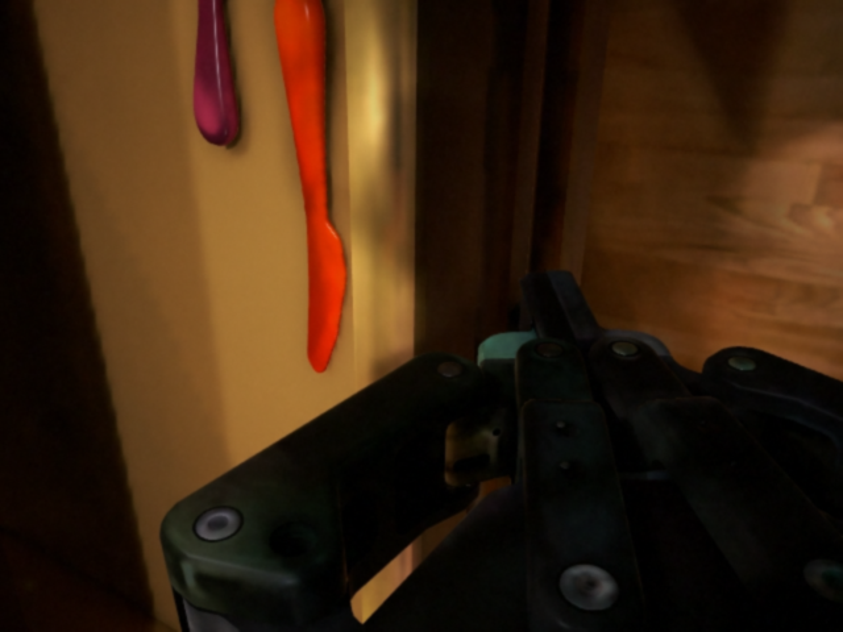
Query: Is the pink plastic knife seen at (214, 123) left or right of the robot hand? Format: JSON
Result: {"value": "left"}
Query: How far forward must the end effector still travel before its fingertips come level with the orange plastic knife seen at (323, 257) in inches? Format: JSON
Result: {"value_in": 6}
Query: Verify: TCP axis passes within 2 inches of point (196, 134). Format: JSON
Result: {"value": false}
